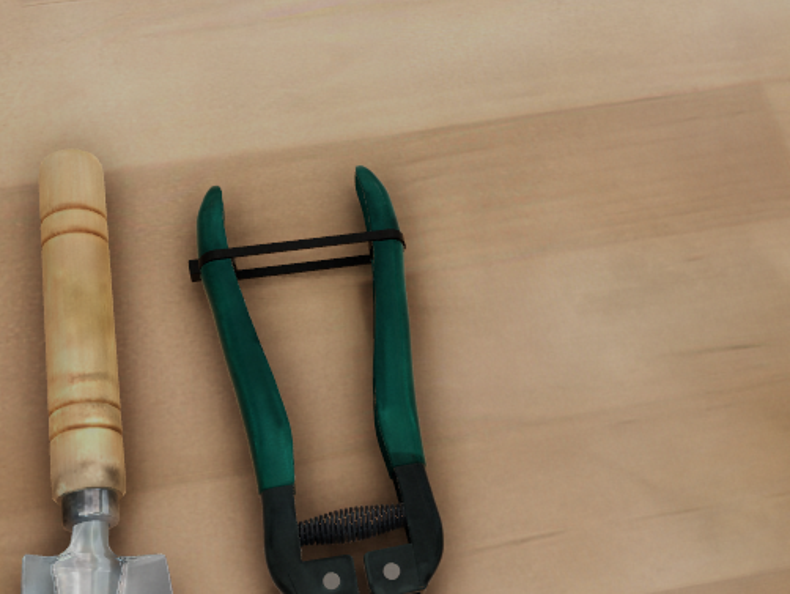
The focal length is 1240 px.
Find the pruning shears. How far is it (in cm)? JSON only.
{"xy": [402, 424], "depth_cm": 30.2}
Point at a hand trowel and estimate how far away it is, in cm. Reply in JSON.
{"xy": [73, 210], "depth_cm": 32.2}
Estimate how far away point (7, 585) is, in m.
0.291
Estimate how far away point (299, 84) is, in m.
0.367
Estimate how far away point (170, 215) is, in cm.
34.3
